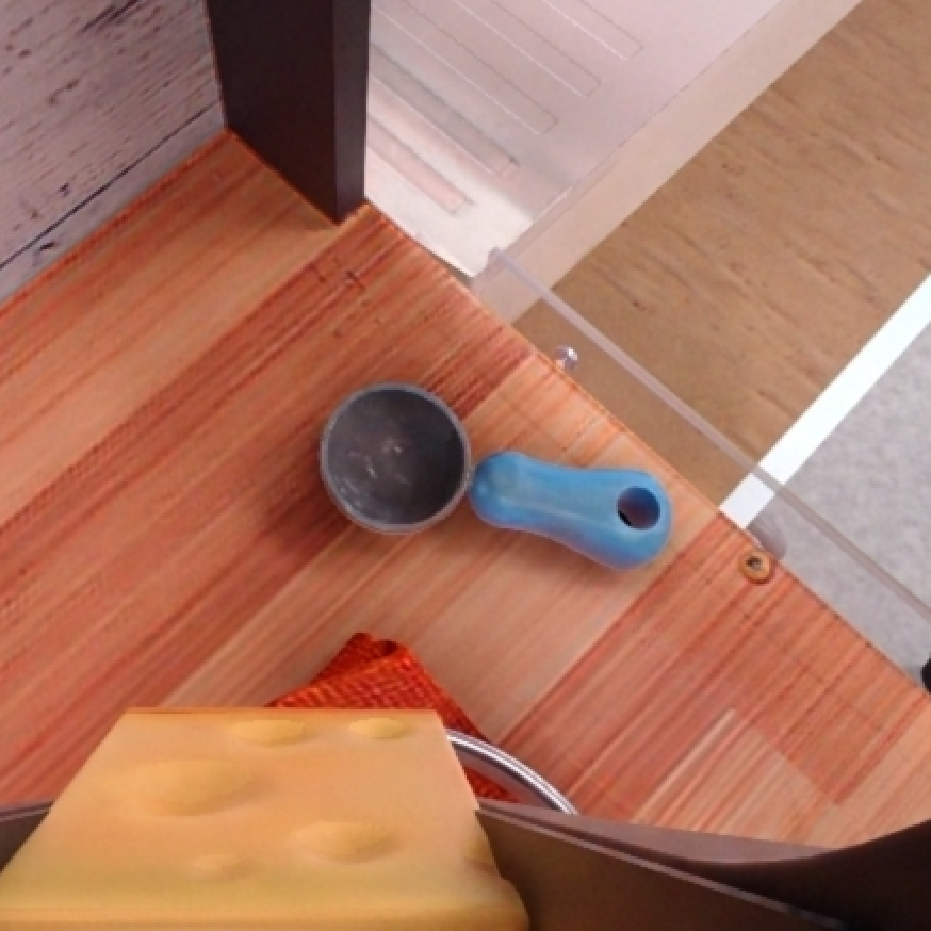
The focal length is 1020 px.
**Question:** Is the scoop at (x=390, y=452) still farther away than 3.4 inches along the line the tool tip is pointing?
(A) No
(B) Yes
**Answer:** (B)

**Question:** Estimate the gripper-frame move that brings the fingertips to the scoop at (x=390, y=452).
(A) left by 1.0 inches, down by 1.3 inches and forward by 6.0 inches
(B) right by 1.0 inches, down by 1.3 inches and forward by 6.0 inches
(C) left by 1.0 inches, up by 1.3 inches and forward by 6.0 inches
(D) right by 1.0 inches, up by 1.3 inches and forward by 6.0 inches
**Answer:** (B)

